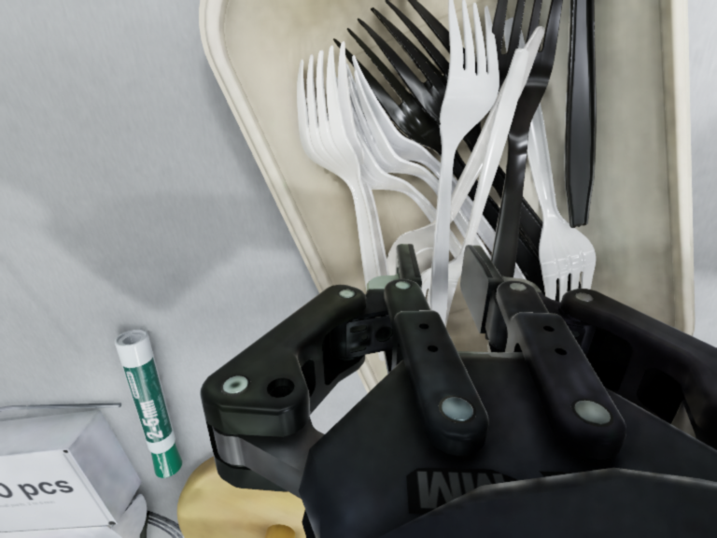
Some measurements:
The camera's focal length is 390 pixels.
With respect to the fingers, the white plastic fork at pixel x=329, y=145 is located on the left.
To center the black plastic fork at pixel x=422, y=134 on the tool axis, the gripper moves 0.3 inches left and 2.1 inches up.
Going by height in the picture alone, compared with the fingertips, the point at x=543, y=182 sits higher.
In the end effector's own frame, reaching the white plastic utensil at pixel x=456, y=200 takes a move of 0.4 inches right, 0.9 inches up and 0.9 inches forward.
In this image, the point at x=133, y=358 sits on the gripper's left.
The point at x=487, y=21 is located 4.0 inches from the end effector's fingertips.
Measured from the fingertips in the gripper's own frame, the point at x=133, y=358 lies 6.7 inches left, 3.0 inches down and 1.0 inches forward.
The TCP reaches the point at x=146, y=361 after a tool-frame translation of 6.5 inches left, 3.2 inches down and 1.2 inches forward.
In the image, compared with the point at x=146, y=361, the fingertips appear higher.
